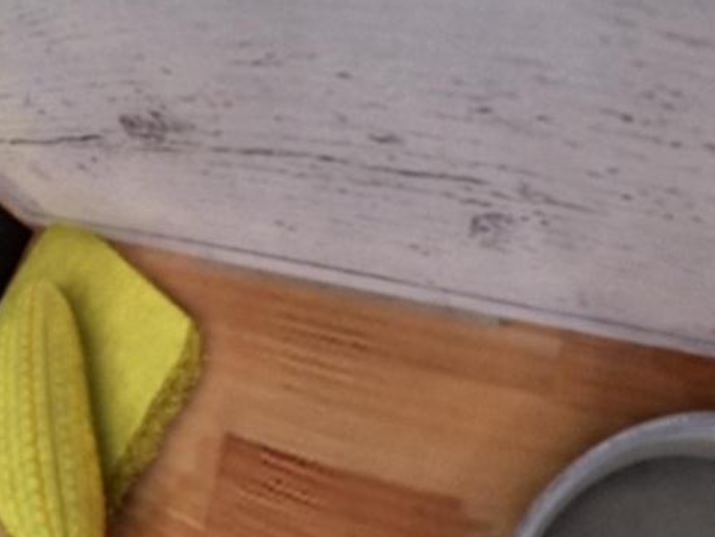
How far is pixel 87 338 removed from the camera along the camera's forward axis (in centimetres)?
17.3

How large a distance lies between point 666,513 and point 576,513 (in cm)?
2.5

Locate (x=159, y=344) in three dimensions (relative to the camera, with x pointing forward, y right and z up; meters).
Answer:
(0.165, -0.065, -0.023)

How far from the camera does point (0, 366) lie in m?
0.144

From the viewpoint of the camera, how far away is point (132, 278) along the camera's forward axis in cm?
18.0

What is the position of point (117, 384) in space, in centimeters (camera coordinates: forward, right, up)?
(16.2, -8.1, -3.6)

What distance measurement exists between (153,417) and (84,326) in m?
0.046

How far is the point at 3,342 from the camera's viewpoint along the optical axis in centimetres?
15.0

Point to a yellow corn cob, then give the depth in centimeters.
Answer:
[65, 450], 13.4 centimeters

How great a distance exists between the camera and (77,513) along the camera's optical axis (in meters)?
0.125

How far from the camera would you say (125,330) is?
170 millimetres

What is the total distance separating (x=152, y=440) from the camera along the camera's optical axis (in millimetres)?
155

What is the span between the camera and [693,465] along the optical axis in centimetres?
11.4

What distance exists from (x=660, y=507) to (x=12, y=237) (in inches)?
10.34

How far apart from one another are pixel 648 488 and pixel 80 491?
15.8 centimetres
